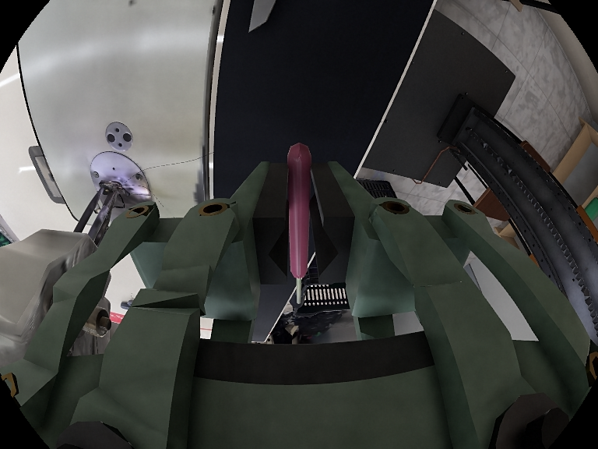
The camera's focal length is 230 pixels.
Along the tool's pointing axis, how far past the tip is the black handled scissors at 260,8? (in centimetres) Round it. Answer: 3 centimetres
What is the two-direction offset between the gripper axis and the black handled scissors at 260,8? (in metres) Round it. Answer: 0.02 metres to the left, then 0.09 metres up
